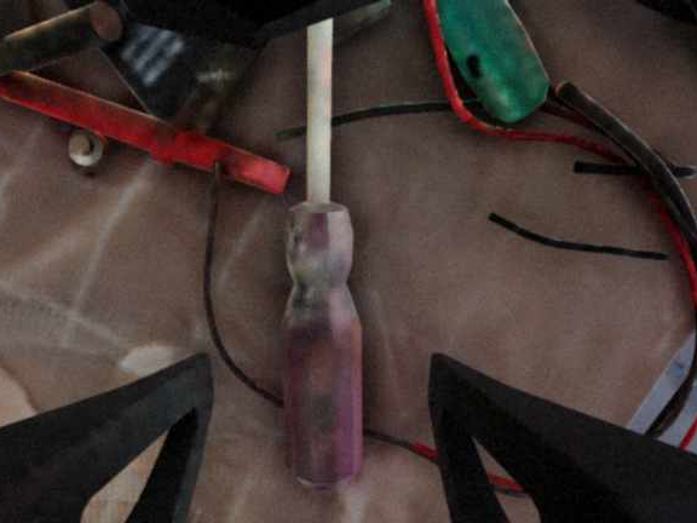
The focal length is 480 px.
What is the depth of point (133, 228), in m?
0.151
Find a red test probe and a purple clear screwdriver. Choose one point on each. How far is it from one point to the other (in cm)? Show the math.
Red test probe: pixel (167, 137), depth ≈ 13.8 cm
Purple clear screwdriver: pixel (315, 228), depth ≈ 12.2 cm
Offset in the image plane ≈ 5.0 cm
Depth offset = 13.8 - 12.2 = 1.6 cm
Distance = sqrt(offset in the image plane^2 + depth offset^2) = sqrt(5.0^2 + 1.6^2) = 5.2 cm
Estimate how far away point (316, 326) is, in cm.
12.7
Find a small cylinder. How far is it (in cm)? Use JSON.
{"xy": [79, 143], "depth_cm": 14.1}
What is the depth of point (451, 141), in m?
0.149
